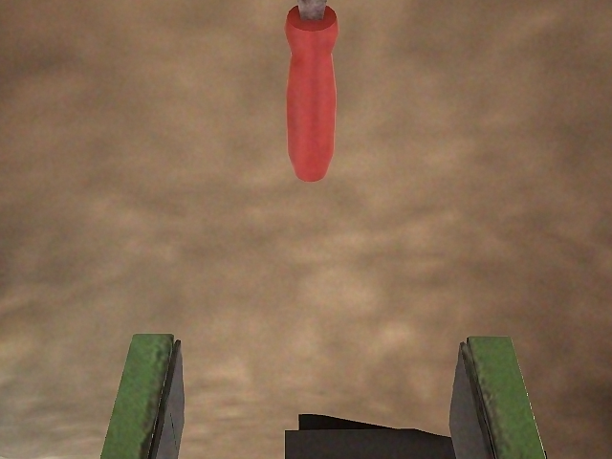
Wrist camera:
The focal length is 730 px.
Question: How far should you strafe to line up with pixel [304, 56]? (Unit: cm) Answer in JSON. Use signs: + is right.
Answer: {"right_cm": -0.3}

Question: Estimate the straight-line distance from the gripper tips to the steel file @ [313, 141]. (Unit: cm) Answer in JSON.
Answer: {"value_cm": 11.4}

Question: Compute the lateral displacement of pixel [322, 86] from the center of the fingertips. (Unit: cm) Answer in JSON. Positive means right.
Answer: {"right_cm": 0.3}

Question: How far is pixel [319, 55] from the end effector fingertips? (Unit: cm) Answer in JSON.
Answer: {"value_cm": 10.8}

